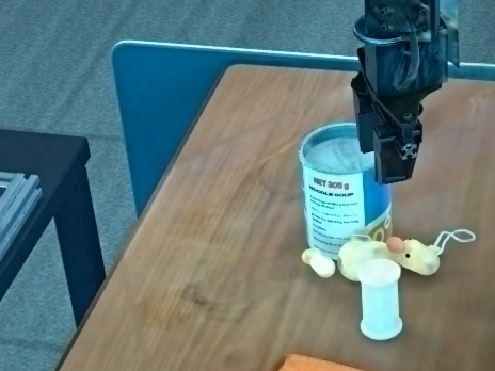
How long is the white cylinder in reality?
2.2 inches
Measure the small cream toy near (354, 256) to the white cylinder near (378, 317), straight line.
2.5 inches
What's the white cylinder's width?
1.0 inches
From where this photo was taken, how far away is the small cream toy near (354, 256)?
46.2 inches
Camera distance of the white cylinder?
44.5 inches
